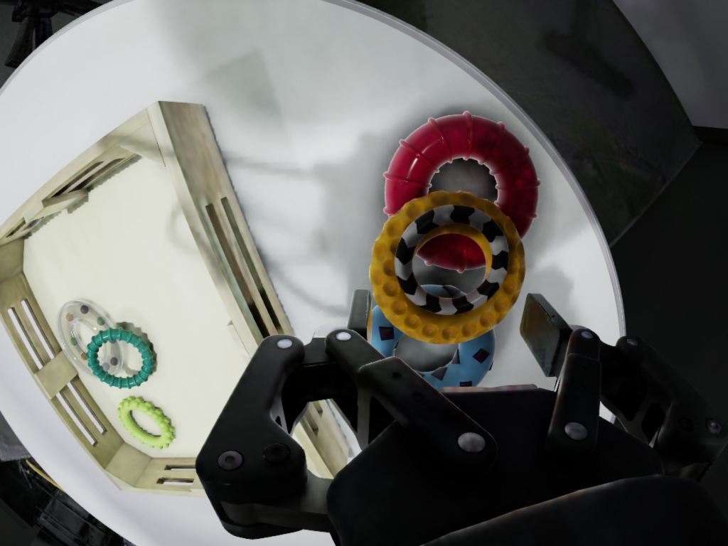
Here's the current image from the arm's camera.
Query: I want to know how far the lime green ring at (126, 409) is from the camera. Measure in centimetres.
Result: The camera is 29.1 centimetres from the lime green ring at (126, 409).
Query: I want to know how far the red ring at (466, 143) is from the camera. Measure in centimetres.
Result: The camera is 18.3 centimetres from the red ring at (466, 143).
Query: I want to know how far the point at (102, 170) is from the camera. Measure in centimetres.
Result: The camera is 21.1 centimetres from the point at (102, 170).
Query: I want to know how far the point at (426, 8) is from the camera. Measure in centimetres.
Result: The camera is 101.9 centimetres from the point at (426, 8).
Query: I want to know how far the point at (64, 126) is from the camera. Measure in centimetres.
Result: The camera is 20.9 centimetres from the point at (64, 126).
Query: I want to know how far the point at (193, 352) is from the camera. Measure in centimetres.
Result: The camera is 27.1 centimetres from the point at (193, 352).
